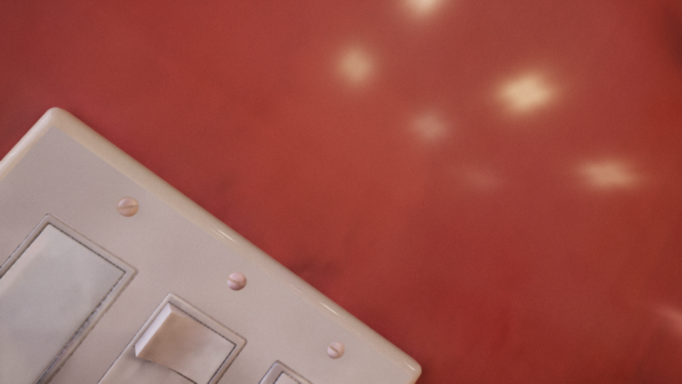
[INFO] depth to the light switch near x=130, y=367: 127 millimeters
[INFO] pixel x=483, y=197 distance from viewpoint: 168 millimeters
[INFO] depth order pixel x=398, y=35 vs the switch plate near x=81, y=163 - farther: pixel x=398, y=35
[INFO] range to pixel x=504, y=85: 170 millimeters
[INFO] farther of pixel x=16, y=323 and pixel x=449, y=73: pixel x=449, y=73
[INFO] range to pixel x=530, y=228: 174 millimeters
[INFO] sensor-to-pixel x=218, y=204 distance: 141 millimeters
